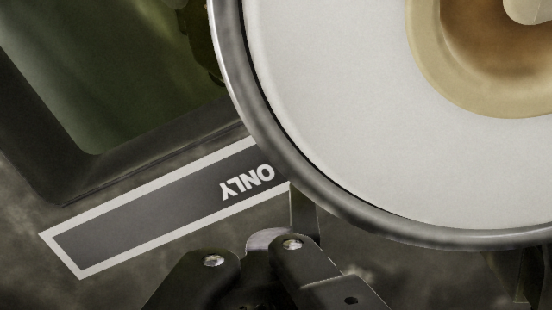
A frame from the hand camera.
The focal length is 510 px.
Looking at pixel (x=516, y=99) and pixel (x=354, y=244), what sits nearer the lens is pixel (x=516, y=99).
Between pixel (x=157, y=94) and pixel (x=303, y=272), the one lying at greater depth is pixel (x=157, y=94).
From the lens, pixel (x=504, y=140) is about 3.2 inches away.
The camera's distance to pixel (x=59, y=76) comes out to 17.8 inches.
Going straight from pixel (x=354, y=244) to pixel (x=59, y=76) covers 12.8 inches.
The distance between the lens and pixel (x=93, y=26) is 21.7 inches.
